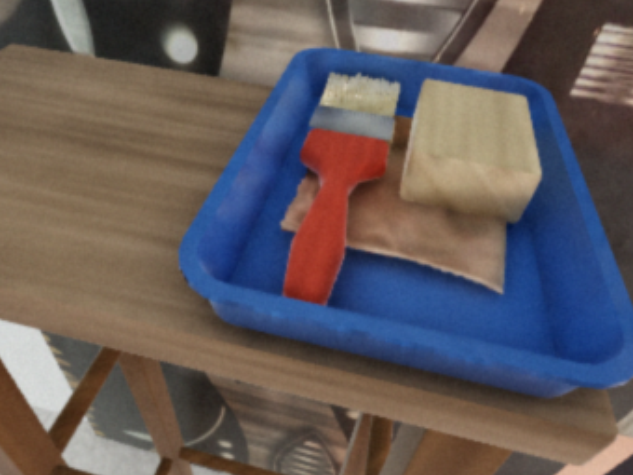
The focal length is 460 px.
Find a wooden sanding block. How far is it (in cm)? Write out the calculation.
Location: (488, 135)
Opposite edges: (409, 137), (539, 163)
Size in the image = sqrt((539 - 409)^2 + (163 - 137)^2) = 133 px
Physical size ≈ 6.3 cm
Depth = focal length * physical size / size in the image = 460 * 6.3 / 133 = 21.8 cm
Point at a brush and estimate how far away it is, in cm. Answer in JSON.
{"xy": [315, 259], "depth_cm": 19.2}
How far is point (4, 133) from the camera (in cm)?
28.6
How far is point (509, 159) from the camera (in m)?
0.224
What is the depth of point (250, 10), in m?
0.420
